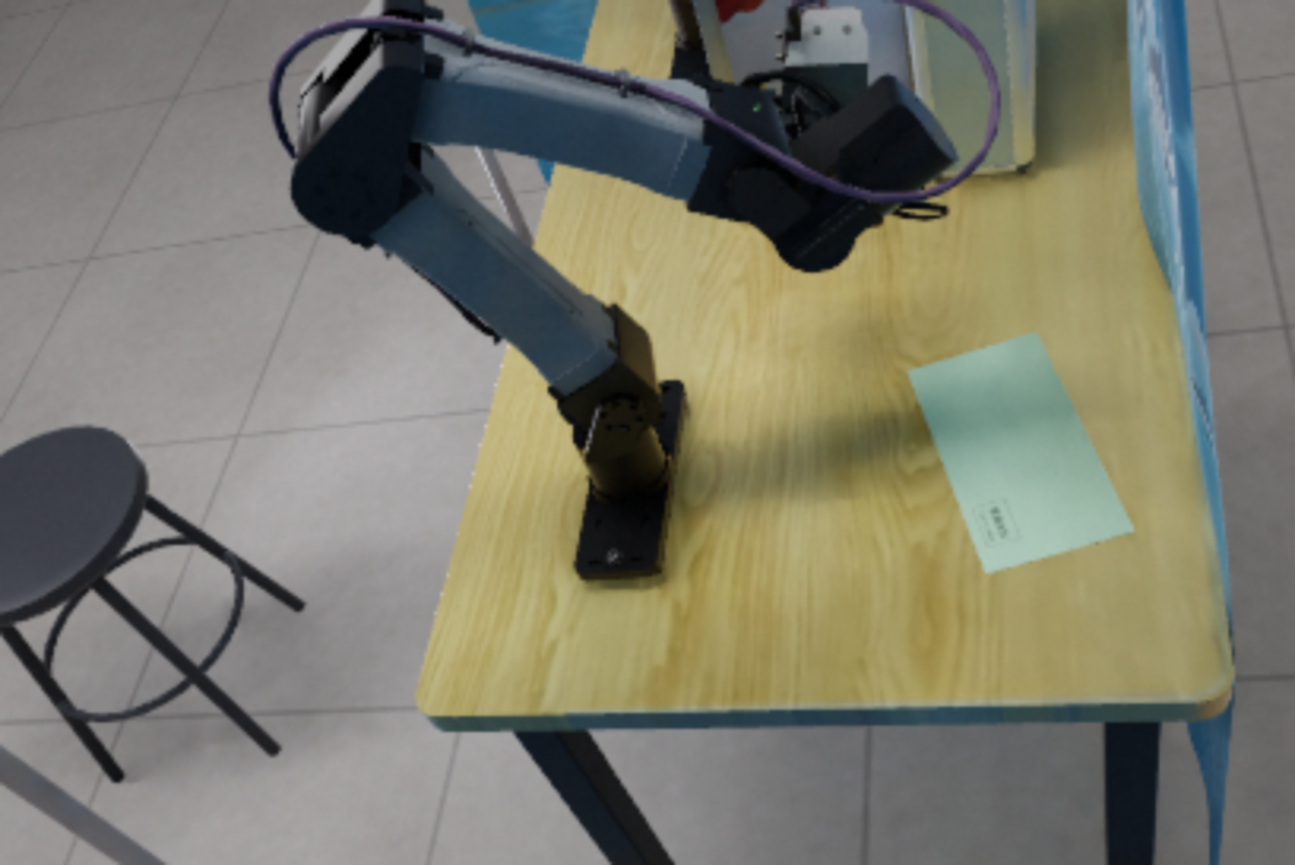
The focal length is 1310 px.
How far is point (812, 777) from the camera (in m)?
1.72
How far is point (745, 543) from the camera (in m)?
1.02
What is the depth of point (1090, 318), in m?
1.06
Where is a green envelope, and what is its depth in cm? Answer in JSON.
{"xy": [979, 397], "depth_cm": 104.5}
